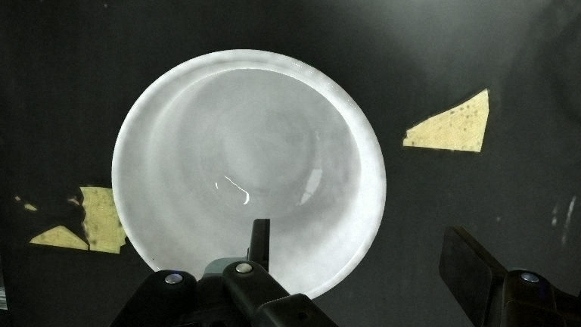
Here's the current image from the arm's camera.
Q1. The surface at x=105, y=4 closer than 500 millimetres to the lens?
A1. yes

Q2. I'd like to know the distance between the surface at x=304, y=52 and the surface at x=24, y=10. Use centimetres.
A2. 17.1 centimetres

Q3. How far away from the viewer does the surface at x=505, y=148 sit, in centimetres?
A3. 25.9 centimetres

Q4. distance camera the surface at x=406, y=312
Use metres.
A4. 0.295 metres

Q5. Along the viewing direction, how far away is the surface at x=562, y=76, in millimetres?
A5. 246 millimetres

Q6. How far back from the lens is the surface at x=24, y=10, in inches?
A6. 9.9 inches

